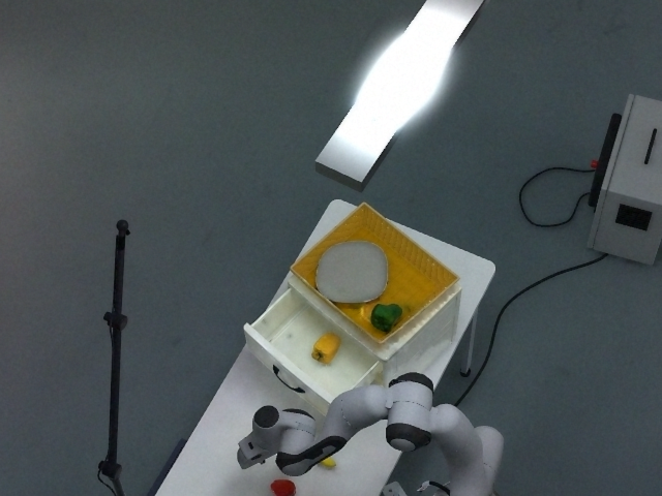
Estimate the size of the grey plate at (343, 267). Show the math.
Actual size ≈ 21.5 cm
Edges: (316, 272), (387, 272)
Size in pixels = 387 - 316 = 71 px
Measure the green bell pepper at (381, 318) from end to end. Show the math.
Actual size ≈ 9.0 cm
Edges: (374, 327), (394, 303)
Size in pixels = √((394 - 374)² + (327 - 303)²) = 31 px
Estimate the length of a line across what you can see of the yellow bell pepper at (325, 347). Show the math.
Actual size ≈ 9.6 cm
Edges: (317, 360), (335, 334)
Size in pixels = √((335 - 317)² + (360 - 334)²) = 32 px
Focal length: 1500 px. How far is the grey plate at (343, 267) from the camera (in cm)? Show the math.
Distance from the camera = focal length × actual size / size in pixels = 1500 × 21.5 / 71 = 454.2 cm
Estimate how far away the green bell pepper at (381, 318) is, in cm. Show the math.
Distance from the camera = focal length × actual size / size in pixels = 1500 × 9.0 / 31 = 435.5 cm
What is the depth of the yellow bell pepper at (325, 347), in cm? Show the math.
Distance from the camera = focal length × actual size / size in pixels = 1500 × 9.6 / 32 = 450.0 cm
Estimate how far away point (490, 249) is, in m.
5.824
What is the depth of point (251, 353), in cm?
476.5
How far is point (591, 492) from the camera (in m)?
5.293
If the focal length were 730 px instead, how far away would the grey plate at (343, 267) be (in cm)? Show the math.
Distance from the camera = focal length × actual size / size in pixels = 730 × 21.5 / 71 = 221.1 cm
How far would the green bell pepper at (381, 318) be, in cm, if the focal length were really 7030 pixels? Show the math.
Distance from the camera = focal length × actual size / size in pixels = 7030 × 9.0 / 31 = 2041.0 cm
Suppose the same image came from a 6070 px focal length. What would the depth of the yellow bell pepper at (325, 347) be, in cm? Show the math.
Distance from the camera = focal length × actual size / size in pixels = 6070 × 9.6 / 32 = 1821.0 cm
